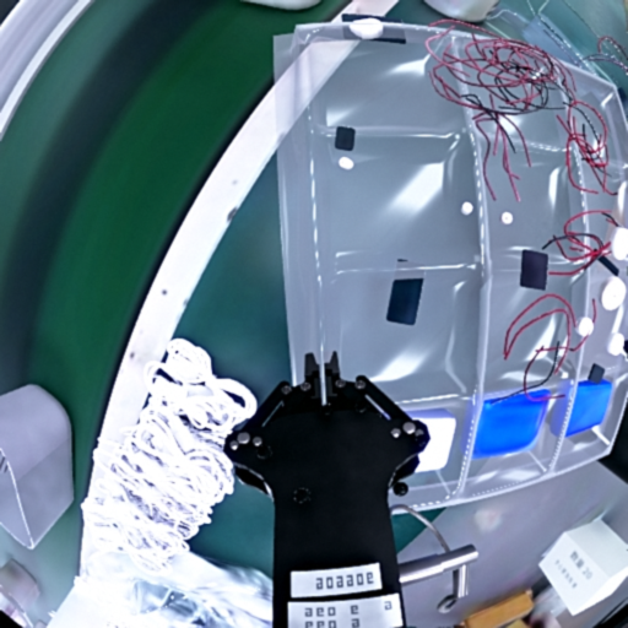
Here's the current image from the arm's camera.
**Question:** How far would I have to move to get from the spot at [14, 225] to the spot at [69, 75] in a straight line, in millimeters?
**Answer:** 205 mm.

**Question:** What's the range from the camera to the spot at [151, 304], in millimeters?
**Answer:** 250 mm.

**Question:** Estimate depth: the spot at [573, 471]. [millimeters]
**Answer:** 1097 mm.

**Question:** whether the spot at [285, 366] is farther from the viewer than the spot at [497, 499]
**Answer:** No.

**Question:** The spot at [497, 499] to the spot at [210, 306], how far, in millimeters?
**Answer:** 1588 mm.

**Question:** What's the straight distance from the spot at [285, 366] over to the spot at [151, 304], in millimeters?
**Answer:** 133 mm.

